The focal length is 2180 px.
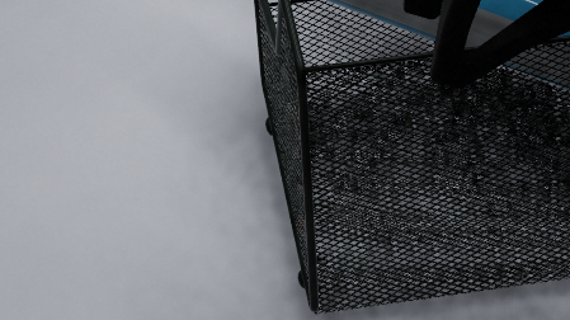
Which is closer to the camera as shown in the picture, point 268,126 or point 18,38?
point 268,126

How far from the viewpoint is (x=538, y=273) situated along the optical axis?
0.999m

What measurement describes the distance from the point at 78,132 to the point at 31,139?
2.4cm

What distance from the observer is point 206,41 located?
1149 mm

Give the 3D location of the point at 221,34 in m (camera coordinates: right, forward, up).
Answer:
(-0.034, 1.153, 0.066)

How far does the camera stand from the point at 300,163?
0.954 m

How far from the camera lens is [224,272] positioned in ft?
3.365

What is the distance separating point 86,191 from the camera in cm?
107.1

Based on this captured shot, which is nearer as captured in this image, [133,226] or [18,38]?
[133,226]

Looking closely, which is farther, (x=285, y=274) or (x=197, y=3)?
(x=197, y=3)

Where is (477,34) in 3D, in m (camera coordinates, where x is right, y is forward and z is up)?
(0.091, 1.024, 0.059)

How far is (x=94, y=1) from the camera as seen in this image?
1179 millimetres

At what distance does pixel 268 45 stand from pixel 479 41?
0.101 m

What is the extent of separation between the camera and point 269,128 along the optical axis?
1086mm

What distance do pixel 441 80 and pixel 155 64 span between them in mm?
327

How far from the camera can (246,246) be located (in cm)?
103.7

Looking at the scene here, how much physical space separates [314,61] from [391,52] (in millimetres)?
48

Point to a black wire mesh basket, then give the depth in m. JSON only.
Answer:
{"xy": [278, 64], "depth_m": 0.998}
